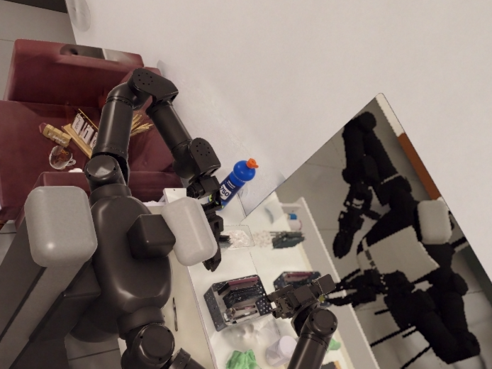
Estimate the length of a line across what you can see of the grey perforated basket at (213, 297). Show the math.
Physical size ≈ 20.7 cm
Opposite edges: (208, 309), (266, 292)
Apparent size = √((266 - 208)² + (309 - 292)²) = 60 px
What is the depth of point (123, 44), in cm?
289.0
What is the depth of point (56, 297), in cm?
112.9
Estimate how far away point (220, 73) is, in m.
2.161
